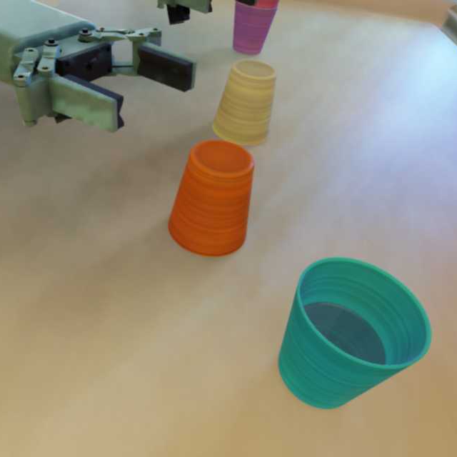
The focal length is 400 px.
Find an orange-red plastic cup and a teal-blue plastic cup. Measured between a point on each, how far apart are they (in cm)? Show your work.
Orange-red plastic cup: pixel (225, 208), depth ≈ 32.9 cm
Teal-blue plastic cup: pixel (350, 326), depth ≈ 27.0 cm
Gap across the image ≈ 11.5 cm
Depth gap = 32.9 - 27.0 = 5.9 cm
Total distance = sqrt(gap across the image^2 + depth gap^2) = sqrt(11.5^2 + 5.9^2) = 12.9 cm
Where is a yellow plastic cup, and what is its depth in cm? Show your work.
Location: (241, 126)
Edge pixels: (221, 97), (272, 107)
Size in the image = sqrt((272 - 221)^2 + (107 - 97)^2) = 52 px
True size ≈ 6.5 cm
Depth = focal length * true size / size in the image = 400 * 6.5 / 52 = 50.0 cm
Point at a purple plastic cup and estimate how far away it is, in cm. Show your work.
Location: (255, 22)
Edge pixels: (251, 54), (256, 7)
Size in the image = sqrt((256 - 251)^2 + (54 - 7)^2) = 47 px
True size ≈ 8.1 cm
Depth = focal length * true size / size in the image = 400 * 8.1 / 47 = 68.9 cm
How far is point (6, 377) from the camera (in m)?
0.263
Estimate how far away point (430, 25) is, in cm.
104.9
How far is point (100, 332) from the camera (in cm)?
29.5
